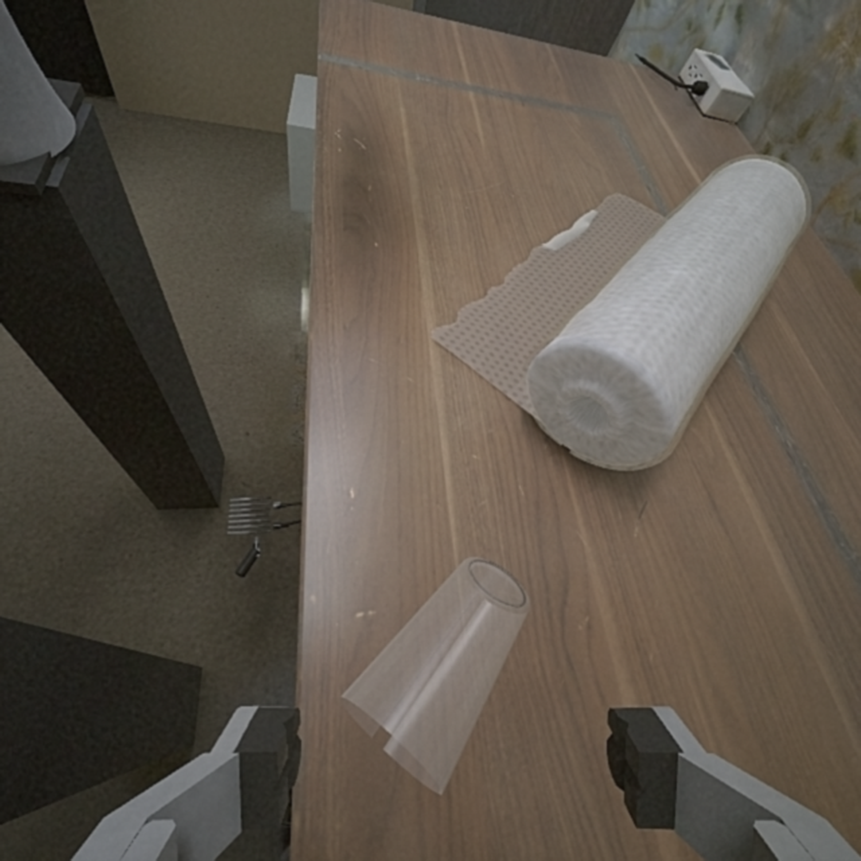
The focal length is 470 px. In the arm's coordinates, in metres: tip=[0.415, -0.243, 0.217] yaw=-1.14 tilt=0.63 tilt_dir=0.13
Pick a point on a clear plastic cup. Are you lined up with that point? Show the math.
Clear plastic cup: pixel (468, 615)
Spot straight below the gripper: (387, 712)
Gap right in the picture ≈ 0.047 m
Gap up in the picture ≈ 0.047 m
Picture right, in the arm's axes = (cos(yaw), sin(yaw)) = (cos(-1.14), sin(-1.14)) = (0.418, -0.909)
Picture up, in the arm's axes = (-sin(yaw), cos(yaw)) = (0.909, 0.418)
Move = gap right × picture right + gap up × picture up = 0.047 × (0.418, -0.909) + 0.047 × (0.909, 0.418) = (0.062, -0.023) m
Goal = tip + move = (0.415, -0.243) + (0.062, -0.023) = (0.477, -0.266) m
Length of the move = √(0.062² + (-0.023)²) = 0.066 m
Lined up (within 0.02 m)? 0.066 ≥ 0.02, so no
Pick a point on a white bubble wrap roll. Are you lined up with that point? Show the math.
White bubble wrap roll: pixel (642, 327)
Spot straight below the gripper: (387, 712)
Gap right in the picture ≈ 0.162 m
Gap up in the picture ≈ 0.230 m
Picture right, in the arm's axes = (cos(yaw), sin(yaw)) = (cos(-1.14), sin(-1.14)) = (0.418, -0.909)
Picture up, in the arm's axes = (-sin(yaw), cos(yaw)) = (0.909, 0.418)
Move = gap right × picture right + gap up × picture up = 0.162 × (0.418, -0.909) + 0.230 × (0.909, 0.418) = (0.277, -0.051) m
Goal = tip + move = (0.415, -0.243) + (0.277, -0.051) = (0.692, -0.294) m
Length of the move = √(0.277² + (-0.051)²) = 0.282 m
Lined up (within 0.02 m)? 0.282 ≥ 0.02, so no
